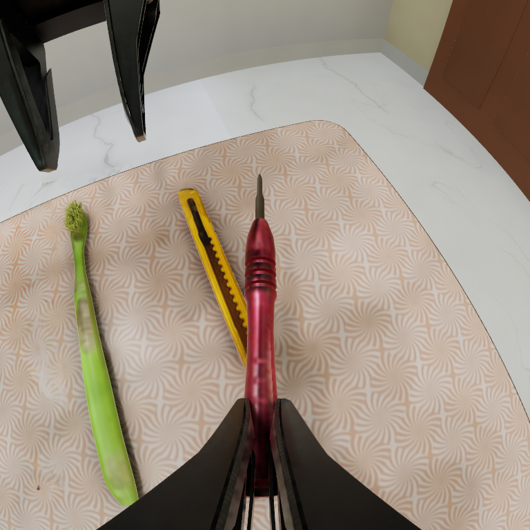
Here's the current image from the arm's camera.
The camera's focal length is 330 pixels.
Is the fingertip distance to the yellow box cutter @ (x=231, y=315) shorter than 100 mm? Yes.
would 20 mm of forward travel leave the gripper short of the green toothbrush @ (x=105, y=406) Yes.
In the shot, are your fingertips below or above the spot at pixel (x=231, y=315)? Below.
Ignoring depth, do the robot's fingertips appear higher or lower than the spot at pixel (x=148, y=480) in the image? Higher.
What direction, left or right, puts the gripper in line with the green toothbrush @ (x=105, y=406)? Left.
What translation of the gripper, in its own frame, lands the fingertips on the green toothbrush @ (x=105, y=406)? Left 77 mm, then down 41 mm, then forward 41 mm.
